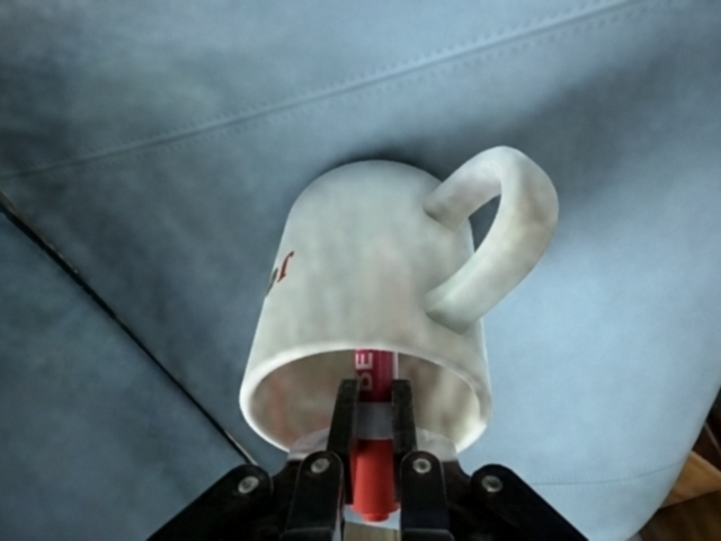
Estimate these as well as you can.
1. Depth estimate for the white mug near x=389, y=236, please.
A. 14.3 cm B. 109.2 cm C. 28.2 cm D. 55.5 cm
A
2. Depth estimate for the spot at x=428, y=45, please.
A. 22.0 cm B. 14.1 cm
B
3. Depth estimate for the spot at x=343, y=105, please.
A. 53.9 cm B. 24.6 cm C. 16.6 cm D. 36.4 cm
C
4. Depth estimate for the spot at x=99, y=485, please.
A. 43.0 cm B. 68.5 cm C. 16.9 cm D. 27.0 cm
D
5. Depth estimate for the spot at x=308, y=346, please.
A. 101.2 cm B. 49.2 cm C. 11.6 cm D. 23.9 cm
C
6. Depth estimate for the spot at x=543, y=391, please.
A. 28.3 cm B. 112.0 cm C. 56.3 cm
A
